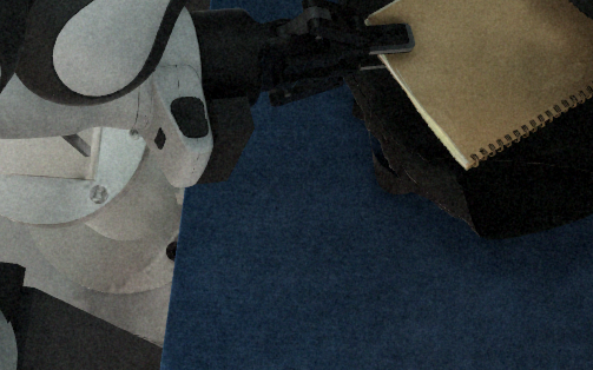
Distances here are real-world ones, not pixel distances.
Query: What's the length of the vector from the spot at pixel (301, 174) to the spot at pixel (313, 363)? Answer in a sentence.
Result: I get 0.16 m.
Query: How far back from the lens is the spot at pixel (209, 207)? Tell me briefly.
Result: Looks like 1.48 m.
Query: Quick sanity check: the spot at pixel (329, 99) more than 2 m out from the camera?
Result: no
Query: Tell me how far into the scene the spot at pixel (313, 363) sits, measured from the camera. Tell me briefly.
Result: 1.45 m from the camera.
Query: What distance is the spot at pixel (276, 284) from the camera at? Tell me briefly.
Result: Approximately 1.47 m.
